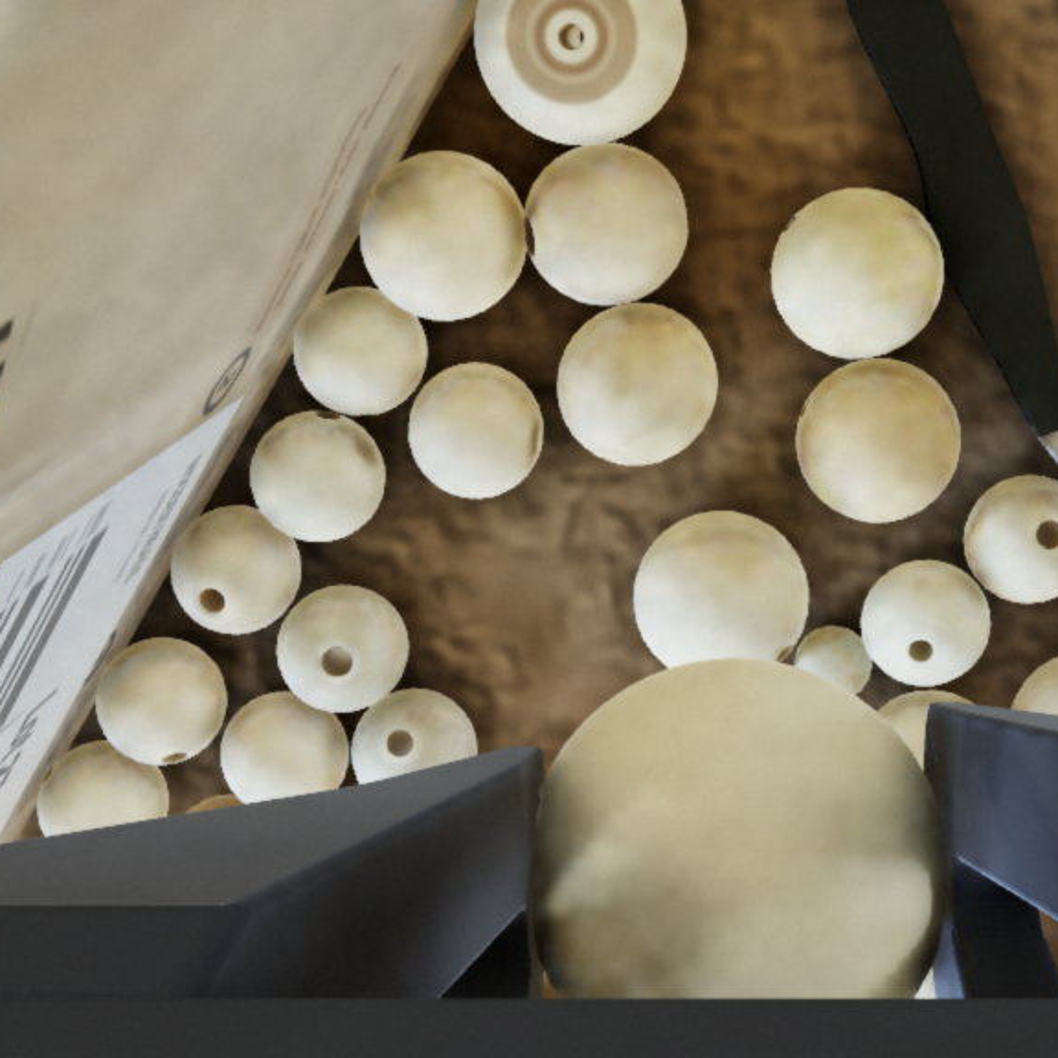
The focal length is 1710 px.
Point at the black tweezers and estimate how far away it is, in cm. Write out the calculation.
Location: (1000, 311)
Edges: (953, 284), (1037, 253)
Apparent size = sqrt((1037 - 953)**2 + (284 - 253)**2) = 90 px
Actual size ~ 1.3 cm
Depth = focal length * actual size / apparent size = 1710 * 1.3 / 90 = 24.7 cm
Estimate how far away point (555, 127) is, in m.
0.23
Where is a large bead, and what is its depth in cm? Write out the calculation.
Location: (607, 237)
Edges: (523, 224), (686, 224)
Apparent size = 686 - 523 = 163 px
Actual size ~ 2.4 cm
Depth = focal length * actual size / apparent size = 1710 * 2.4 / 163 = 25.2 cm
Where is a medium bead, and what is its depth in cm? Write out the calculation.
Location: (147, 704)
Edges: (95, 700), (227, 700)
Apparent size = 227 - 95 = 132 px
Actual size ~ 2.0 cm
Depth = focal length * actual size / apparent size = 1710 * 2.0 / 132 = 25.9 cm
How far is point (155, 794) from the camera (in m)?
0.27
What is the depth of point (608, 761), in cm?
11.5
